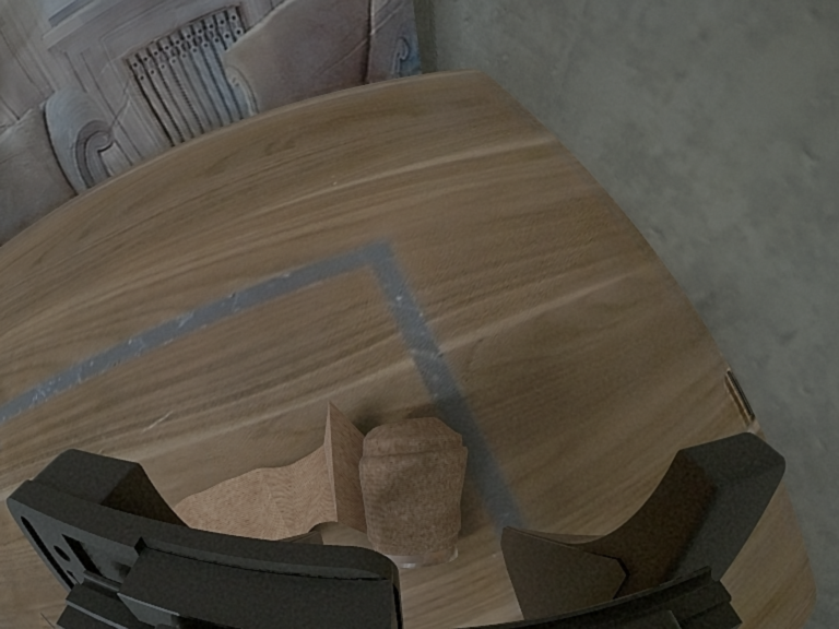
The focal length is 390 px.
**Question:** The tan wrap near <403, 501>, left or right of the fingertips, and how much? Write numbers in words.
**Answer:** Three millimetres to the left.

**Question:** Give the straight-line distance between point <389, 413> and the tool tip. Write numbers in words.
**Answer:** One hundred millimetres.

**Question:** Relative to the gripper's current aim, how far over and up or down is point <176, 182>? Write numbers in words.
**Answer:** Two hundred thirty-seven millimetres to the left and one hundred sixty-four millimetres up.

**Question:** How much does the wrist need to advance for the fingertips to be even with the tan wrap near <403, 501>? Write numbers in words.
**Answer:** Twenty-five millimetres.

